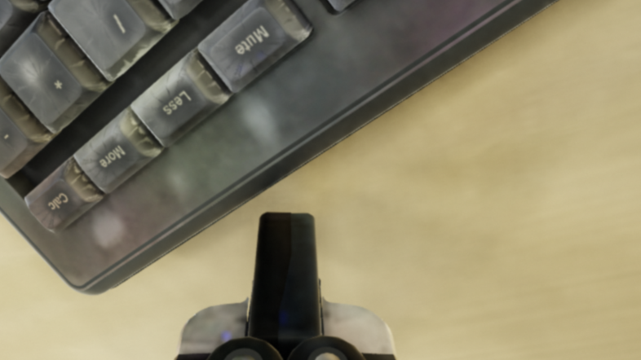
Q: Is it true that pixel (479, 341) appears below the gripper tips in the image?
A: Yes.
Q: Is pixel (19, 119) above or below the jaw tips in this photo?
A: Above.
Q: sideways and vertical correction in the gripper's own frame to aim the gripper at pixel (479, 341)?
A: Right by 0.052 meters and down by 0.037 meters.
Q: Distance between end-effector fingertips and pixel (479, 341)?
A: 0.064 meters.
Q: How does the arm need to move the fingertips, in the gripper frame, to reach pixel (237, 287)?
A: Left by 0.014 meters, down by 0.030 meters and forward by 0.020 meters.
